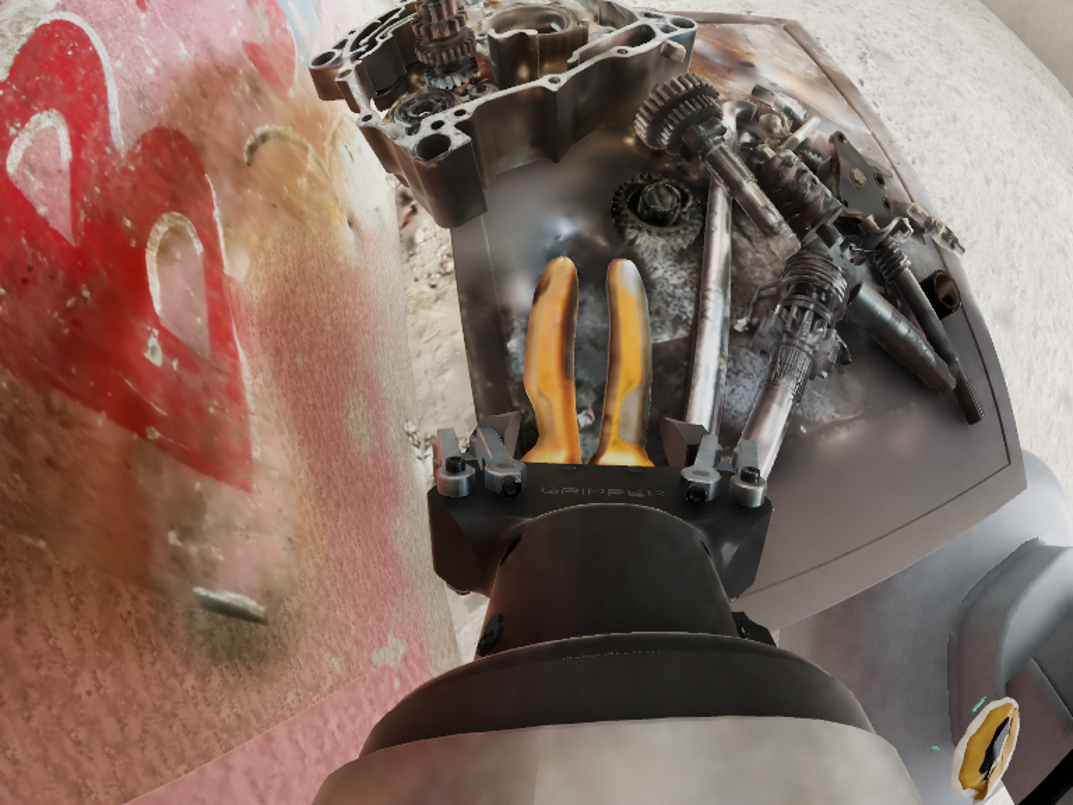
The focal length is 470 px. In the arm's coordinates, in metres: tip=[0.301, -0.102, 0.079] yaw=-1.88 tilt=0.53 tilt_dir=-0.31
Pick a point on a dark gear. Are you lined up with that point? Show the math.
Dark gear: pixel (675, 231)
Spot straight below the gripper: (589, 419)
Offset right in the picture ≈ 0.049 m
Offset up in the picture ≈ 0.111 m
Picture right, in the arm's axes = (cos(yaw), sin(yaw)) = (cos(-1.88), sin(-1.88)) = (-0.304, -0.953)
Picture up, in the arm's axes = (-sin(yaw), cos(yaw)) = (0.953, -0.304)
Move = offset right · picture right + offset up · picture up = 0.049 · (-0.304, -0.953) + 0.111 · (0.953, -0.304) = (0.091, -0.080) m
New position = tip + move = (0.301, -0.102) + (0.091, -0.080) = (0.392, -0.182) m
Distance to move = √(0.091² + (-0.080)²) = 0.121 m
Lined up (within 0.02 m)? 0.121 ≥ 0.02, so no
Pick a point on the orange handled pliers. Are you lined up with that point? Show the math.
Orange handled pliers: pixel (548, 322)
Spot straight below the gripper: (589, 419)
Offset right in the picture ≈ -0.022 m
Offset up in the picture ≈ 0.045 m
Picture right, in the arm's axes = (cos(yaw), sin(yaw)) = (cos(-1.88), sin(-1.88)) = (-0.304, -0.953)
Picture up, in the arm's axes = (-sin(yaw), cos(yaw)) = (0.953, -0.304)
Move = offset right · picture right + offset up · picture up = -0.022 · (-0.304, -0.953) + 0.045 · (0.953, -0.304) = (0.050, 0.007) m
New position = tip + move = (0.301, -0.102) + (0.050, 0.007) = (0.351, -0.095) m
Distance to move = √(0.050² + 0.007²) = 0.050 m
Lined up (within 0.02 m)? 0.050 ≥ 0.02, so no
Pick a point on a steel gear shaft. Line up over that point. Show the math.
Steel gear shaft: pixel (685, 132)
Spot straight below the gripper: (589, 419)
Offset right in the picture ≈ 0.056 m
Offset up in the picture ≈ 0.169 m
Picture right, in the arm's axes = (cos(yaw), sin(yaw)) = (cos(-1.88), sin(-1.88)) = (-0.304, -0.953)
Picture up, in the arm's axes = (-sin(yaw), cos(yaw)) = (0.953, -0.304)
Move = offset right · picture right + offset up · picture up = 0.056 · (-0.304, -0.953) + 0.169 · (0.953, -0.304) = (0.144, -0.105) m
New position = tip + move = (0.301, -0.102) + (0.144, -0.105) = (0.445, -0.207) m
Distance to move = √(0.144² + (-0.105)²) = 0.178 m
Already lined up (within 0.02 m)? 0.178 ≥ 0.02, so no
